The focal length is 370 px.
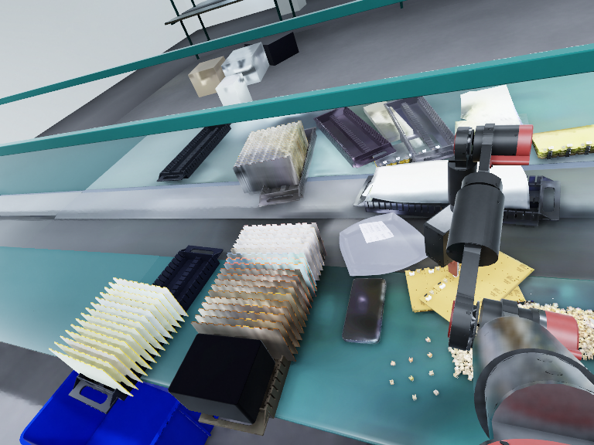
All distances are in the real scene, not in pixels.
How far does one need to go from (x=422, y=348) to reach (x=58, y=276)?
1210 millimetres

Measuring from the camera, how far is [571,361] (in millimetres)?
199

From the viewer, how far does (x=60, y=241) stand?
4.854ft

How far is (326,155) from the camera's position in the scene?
1.33 m

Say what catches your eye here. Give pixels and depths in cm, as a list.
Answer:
- black box (235, 380): 63.4 cm
- translucent plastic bag (370, 237): 91.7 cm
- rack (527, 217): 81.6 cm
- white sheet (416, 178): 101.0 cm

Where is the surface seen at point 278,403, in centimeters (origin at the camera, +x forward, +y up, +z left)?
(69.6, -34.3, 3.6)

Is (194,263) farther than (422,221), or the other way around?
(194,263)

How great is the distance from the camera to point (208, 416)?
27.49 inches

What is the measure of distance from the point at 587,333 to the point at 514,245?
0.776ft

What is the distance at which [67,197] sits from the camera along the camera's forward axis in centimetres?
178.4

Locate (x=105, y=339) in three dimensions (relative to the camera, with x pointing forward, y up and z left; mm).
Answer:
(821, -261, 426)

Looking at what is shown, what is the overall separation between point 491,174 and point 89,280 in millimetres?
1199

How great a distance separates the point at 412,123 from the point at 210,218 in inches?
30.62

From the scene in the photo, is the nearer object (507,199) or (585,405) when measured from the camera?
(585,405)

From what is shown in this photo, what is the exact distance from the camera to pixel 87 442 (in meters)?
1.62

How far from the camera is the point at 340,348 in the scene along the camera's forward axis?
745mm

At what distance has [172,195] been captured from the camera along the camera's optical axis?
1466 mm

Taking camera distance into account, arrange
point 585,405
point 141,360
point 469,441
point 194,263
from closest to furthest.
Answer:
point 585,405 < point 469,441 < point 141,360 < point 194,263
